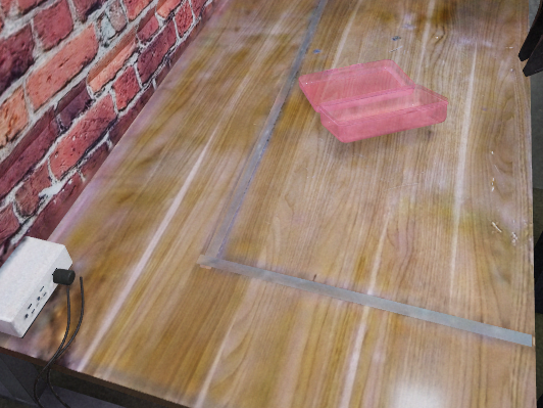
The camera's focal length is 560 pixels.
What is the distance between the camera and the white power outlet box at pixel [15, 282]? Say it as you would aloud. Answer: seven hundred seventy-five millimetres
From the camera, how far is the spot at [146, 138]? Say it as you would aloud. Answer: one thousand fifty-six millimetres
Using depth, how far is the white power outlet box at pixel [15, 282] from the spot at [146, 138]? Say it as you would aloud. Answer: three hundred eighty-eight millimetres
Between the pink pencil case at pixel [336, 94] and the spot at [436, 224], what's closest to the camera? Answer: the spot at [436, 224]
Distance, the pink pencil case at pixel [336, 94] to the spot at [203, 309]? Say it as you would aloud. Answer: five hundred forty-eight millimetres
